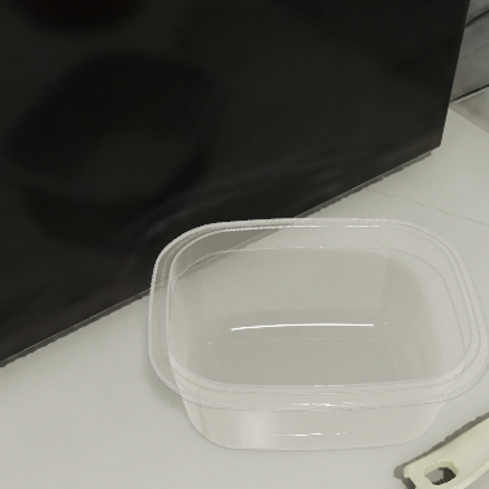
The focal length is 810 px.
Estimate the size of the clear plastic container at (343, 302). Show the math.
Actual span ≈ 15.4 cm
Edge pixels: (146, 333), (488, 333)
Span in the image = 488 - 146 = 342 px
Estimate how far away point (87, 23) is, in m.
0.335
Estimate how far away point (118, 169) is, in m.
0.391
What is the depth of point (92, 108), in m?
0.361
